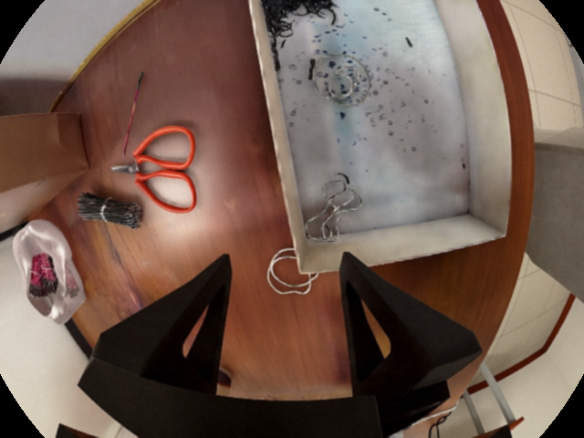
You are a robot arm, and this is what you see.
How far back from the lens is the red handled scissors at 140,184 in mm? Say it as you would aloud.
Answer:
One hundred eighty-three millimetres
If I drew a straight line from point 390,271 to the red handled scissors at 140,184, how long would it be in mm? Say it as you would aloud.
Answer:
Two hundred forty-nine millimetres
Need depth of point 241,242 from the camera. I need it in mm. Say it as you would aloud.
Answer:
One hundred ninety-nine millimetres
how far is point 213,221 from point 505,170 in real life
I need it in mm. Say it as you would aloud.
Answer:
Two hundred forty millimetres
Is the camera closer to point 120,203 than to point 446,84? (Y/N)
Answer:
N
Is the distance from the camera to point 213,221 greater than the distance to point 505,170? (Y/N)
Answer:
Y
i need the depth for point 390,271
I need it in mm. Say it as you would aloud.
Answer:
One hundred ninety-four millimetres
